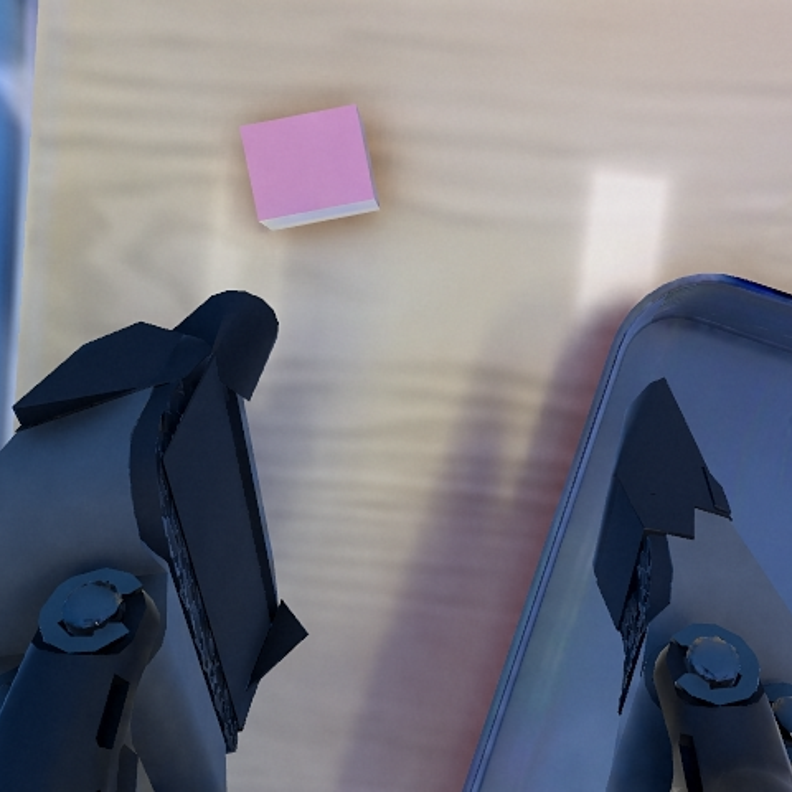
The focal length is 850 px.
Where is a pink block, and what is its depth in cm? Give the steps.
Location: (302, 172)
Endpoints: (251, 179), (369, 156)
Apparent span = √((369 - 251)² + (179 - 156)²) = 120 px
Physical span ≈ 3.0 cm
Depth = focal length × physical span / apparent span = 850 × 3.0 / 120 = 21.2 cm
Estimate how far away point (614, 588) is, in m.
0.12
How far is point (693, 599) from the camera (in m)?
0.10
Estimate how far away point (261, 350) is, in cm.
10.1
